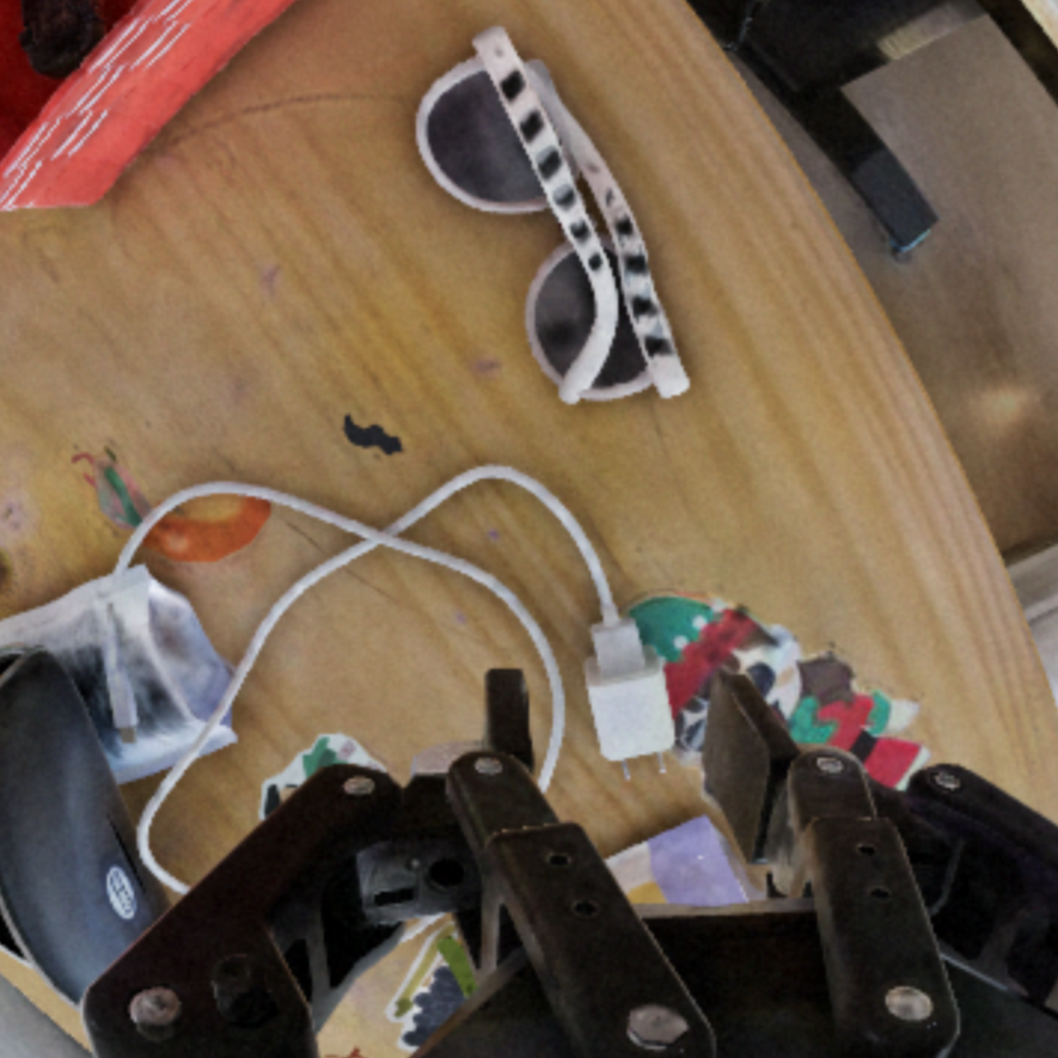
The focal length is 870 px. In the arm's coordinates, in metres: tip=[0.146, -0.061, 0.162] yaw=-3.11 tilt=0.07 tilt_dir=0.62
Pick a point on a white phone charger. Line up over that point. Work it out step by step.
White phone charger: at (631, 732)
Going straight down, the gripper lands at: (582, 551)
Error right in the picture ~ 0.021 m
Error up in the picture ~ -0.060 m
Picture right, in the arm's axes = (cos(yaw), sin(yaw)) = (cos(-3.11), sin(-3.11)) = (-1.000, -0.032)
Picture up, in the arm's axes = (-sin(yaw), cos(yaw)) = (0.032, -1.000)
Move = error right * picture right + error up * picture up = 0.021 * (-1.000, -0.032) + (-0.060) * (0.032, -1.000) = (-0.023, 0.059) m
Target = tip + move = (0.146, -0.061) + (-0.023, 0.059) = (0.123, -0.002) m
Length of the move = sqrt((-0.023)**2 + 0.059**2) = 0.063 m
Lined up before the move (within 0.02 m)? 0.063 >= 0.02, so no
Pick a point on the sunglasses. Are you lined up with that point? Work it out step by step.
Sunglasses: at (533, 147)
Going straight down, the gripper lands at: (582, 551)
Error right in the picture ~ -0.021 m
Error up in the picture ~ 0.123 m
Picture right, in the arm's axes = (cos(yaw), sin(yaw)) = (cos(-3.11), sin(-3.11)) = (-1.000, -0.032)
Picture up, in the arm's axes = (-sin(yaw), cos(yaw)) = (0.032, -1.000)
Move = error right * picture right + error up * picture up = -0.021 * (-1.000, -0.032) + 0.123 * (0.032, -1.000) = (0.025, -0.122) m
Target = tip + move = (0.146, -0.061) + (0.025, -0.122) = (0.171, -0.183) m
Length of the move = sqrt(0.025**2 + (-0.122)**2) = 0.125 m
Lined up (within 0.02 m)? 0.125 >= 0.02, so no
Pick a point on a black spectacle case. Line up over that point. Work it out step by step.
Black spectacle case: at (63, 812)
Going straight down, the gripper lands at: (582, 551)
Error right in the picture ~ -0.167 m
Error up in the picture ~ -0.080 m
Picture right, in the arm's axes = (cos(yaw), sin(yaw)) = (cos(-3.11), sin(-3.11)) = (-1.000, -0.032)
Picture up, in the arm's axes = (-sin(yaw), cos(yaw)) = (0.032, -1.000)
Move = error right * picture right + error up * picture up = -0.167 * (-1.000, -0.032) + (-0.080) * (0.032, -1.000) = (0.164, 0.085) m
Target = tip + move = (0.146, -0.061) + (0.164, 0.085) = (0.310, 0.024) m
Length of the move = sqrt(0.164**2 + 0.085**2) = 0.185 m
Lined up before the move (within 0.02 m)? 0.185 >= 0.02, so no
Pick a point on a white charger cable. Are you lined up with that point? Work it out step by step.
White charger cable: at (129, 551)
Going straight down, the gripper lands at: (582, 551)
Error right in the picture ~ -0.151 m
Error up in the picture ~ -0.005 m
Picture right, in the arm's axes = (cos(yaw), sin(yaw)) = (cos(-3.11), sin(-3.11)) = (-1.000, -0.032)
Picture up, in the arm's axes = (-sin(yaw), cos(yaw)) = (0.032, -1.000)
Move = error right * picture right + error up * picture up = -0.151 * (-1.000, -0.032) + (-0.005) * (0.032, -1.000) = (0.151, 0.010) m
Target = tip + move = (0.146, -0.061) + (0.151, 0.010) = (0.297, -0.051) m
Length of the move = sqrt(0.151**2 + 0.010**2) = 0.151 m
Lined up (within 0.02 m)? 0.151 >= 0.02, so no
